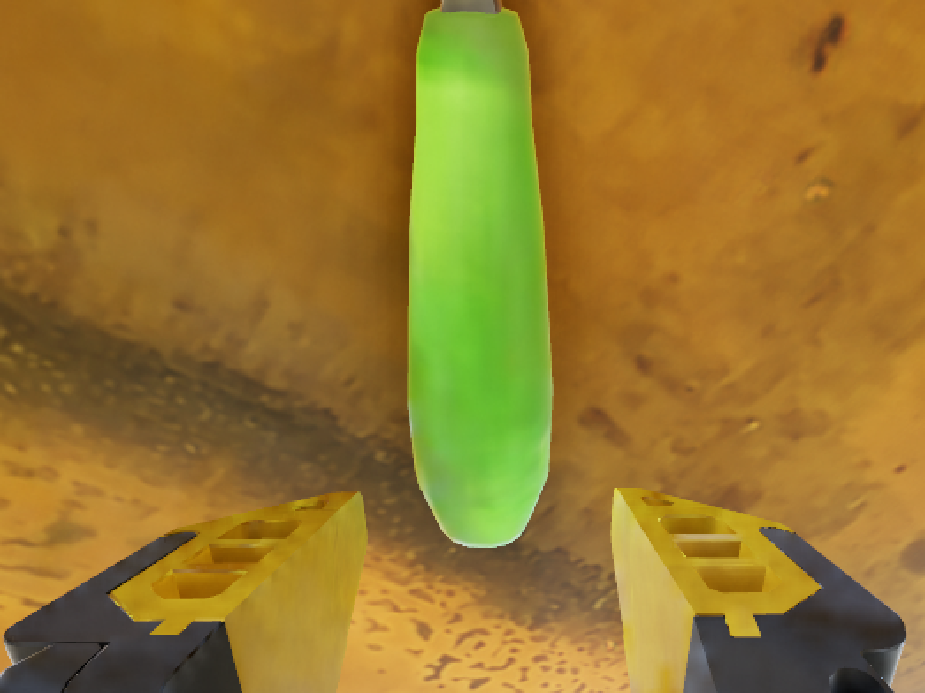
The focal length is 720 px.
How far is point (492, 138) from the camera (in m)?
0.129
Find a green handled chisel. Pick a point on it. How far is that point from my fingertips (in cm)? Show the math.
Where the fingertips would meet: at (490, 518), depth ≈ 15.2 cm
Green handled chisel: at (466, 39), depth ≈ 12.2 cm
Forward = object depth − fingertip depth = 12.2 − 15.2 = -3.0 cm
Right of the fingertips ≈ -0.3 cm
Down from the fingertips ≈ -8.8 cm
Total distance = √(forward² + right² + down²) = √((-3.0)² + (-0.3)² + (-8.8)²) = 9.3 cm
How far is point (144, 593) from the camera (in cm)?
9.6
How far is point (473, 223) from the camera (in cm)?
13.5
